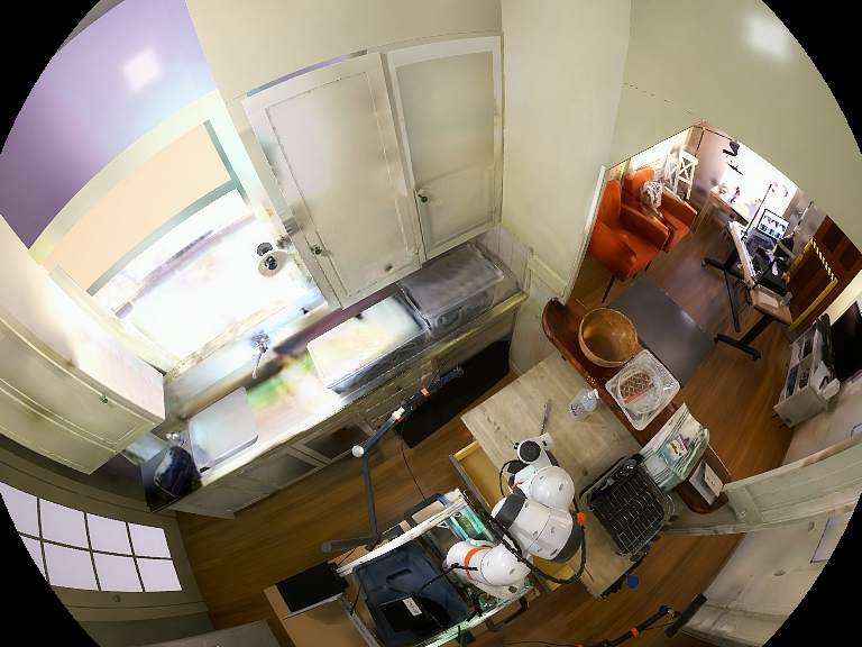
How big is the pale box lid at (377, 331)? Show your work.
True size: about 56.6 cm
Endpoints: (316, 367), (414, 310)
Size in pixels = sqrt((414 - 316)^2 + (367 - 310)^2) = 113 px
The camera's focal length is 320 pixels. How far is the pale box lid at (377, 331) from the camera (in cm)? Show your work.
Distance = focal length * true size / size in pixels = 320 * 56.6 / 113 = 160.3 cm
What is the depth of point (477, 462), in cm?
147.4
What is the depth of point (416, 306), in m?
1.438
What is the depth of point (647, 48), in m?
0.461
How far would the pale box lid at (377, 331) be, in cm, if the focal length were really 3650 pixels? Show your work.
Distance = focal length * true size / size in pixels = 3650 * 56.6 / 113 = 1828.2 cm
